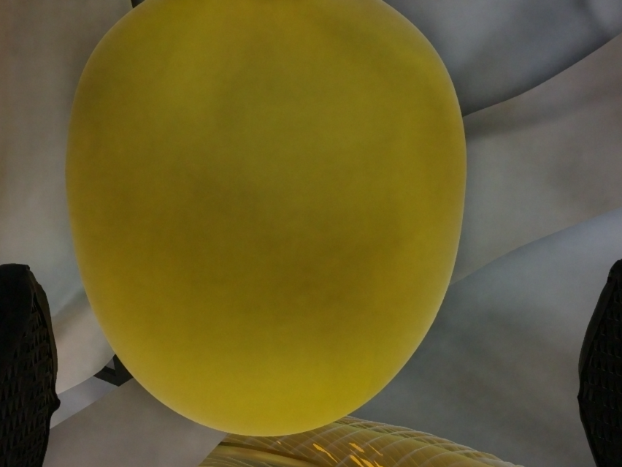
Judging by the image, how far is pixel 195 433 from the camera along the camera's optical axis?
170 millimetres

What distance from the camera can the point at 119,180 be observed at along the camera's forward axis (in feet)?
0.358

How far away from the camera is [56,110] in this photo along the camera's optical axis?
0.143 m

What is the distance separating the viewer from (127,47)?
0.369ft

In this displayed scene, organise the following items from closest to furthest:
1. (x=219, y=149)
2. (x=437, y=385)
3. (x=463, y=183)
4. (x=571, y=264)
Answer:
(x=219, y=149) < (x=463, y=183) < (x=571, y=264) < (x=437, y=385)

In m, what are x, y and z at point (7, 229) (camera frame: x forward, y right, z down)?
(0.141, -0.051, -0.001)

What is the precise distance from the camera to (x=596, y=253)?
0.519 feet

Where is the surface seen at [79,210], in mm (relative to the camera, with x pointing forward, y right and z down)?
(118, -32, -3)

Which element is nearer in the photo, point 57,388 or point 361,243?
point 361,243

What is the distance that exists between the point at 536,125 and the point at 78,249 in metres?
0.072

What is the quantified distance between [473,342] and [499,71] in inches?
2.63

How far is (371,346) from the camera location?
0.409ft

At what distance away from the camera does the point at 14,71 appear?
0.134 meters

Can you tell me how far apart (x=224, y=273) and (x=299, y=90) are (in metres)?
0.025

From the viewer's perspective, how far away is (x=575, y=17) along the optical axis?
0.133m

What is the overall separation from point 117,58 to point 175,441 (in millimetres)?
85

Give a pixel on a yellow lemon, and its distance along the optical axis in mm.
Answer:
(266, 280), 110 mm

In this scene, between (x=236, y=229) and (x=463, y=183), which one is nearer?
(x=236, y=229)
